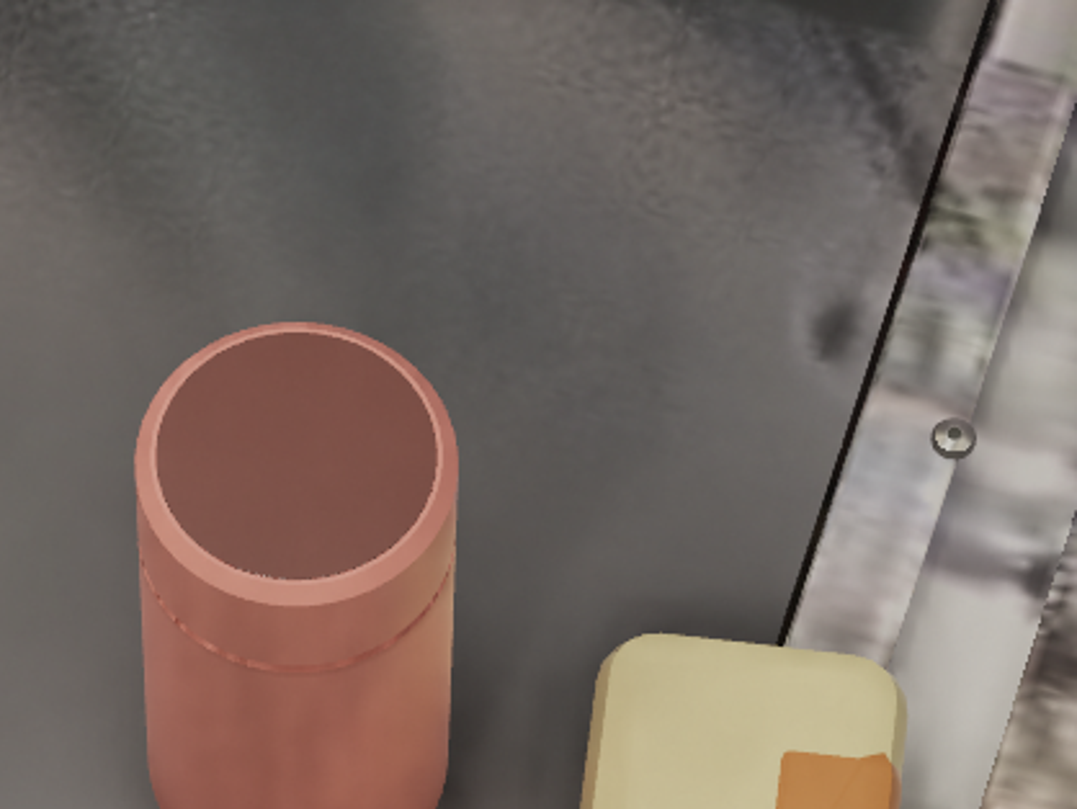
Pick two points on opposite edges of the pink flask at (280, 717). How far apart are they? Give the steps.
Real span ≈ 6.1 cm
Endpoints: (147, 722), (450, 712)
Span in pixels = sqrt((450 - 147)^2 + (722 - 712)^2) = 303 px
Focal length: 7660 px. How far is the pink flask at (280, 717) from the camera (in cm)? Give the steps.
Depth = focal length * real span / span in pixels = 7660 * 6.1 / 303 = 154.2 cm
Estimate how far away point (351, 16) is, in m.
1.665
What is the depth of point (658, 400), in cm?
162.1
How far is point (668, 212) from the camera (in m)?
1.641
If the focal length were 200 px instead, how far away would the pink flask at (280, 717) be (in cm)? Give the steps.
Depth = focal length * real span / span in pixels = 200 * 6.1 / 303 = 4.0 cm
